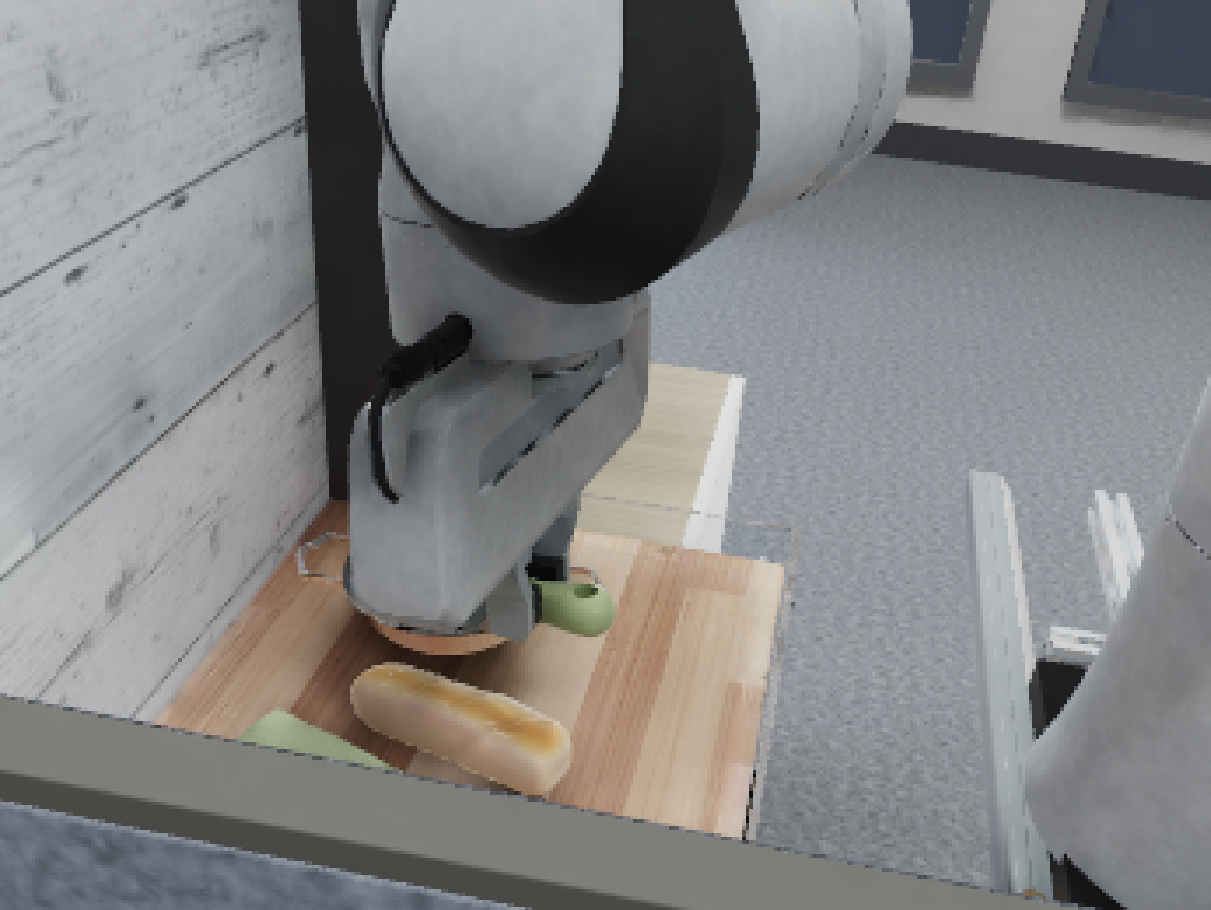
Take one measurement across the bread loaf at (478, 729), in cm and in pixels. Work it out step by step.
True size ≈ 9.8 cm
Edge pixels: (357, 678), (566, 766)
Apparent size = sqrt((566 - 357)^2 + (766 - 678)^2) = 227 px
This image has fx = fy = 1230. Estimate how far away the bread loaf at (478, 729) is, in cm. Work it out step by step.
Distance = focal length * true size / apparent size = 1230 * 9.8 / 227 = 53.1 cm
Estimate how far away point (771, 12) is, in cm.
29.1
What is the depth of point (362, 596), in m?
0.399
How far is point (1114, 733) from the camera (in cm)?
45.3
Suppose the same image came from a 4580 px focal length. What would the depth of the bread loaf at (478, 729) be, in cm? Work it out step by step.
Distance = focal length * true size / apparent size = 4580 * 9.8 / 227 = 197.7 cm
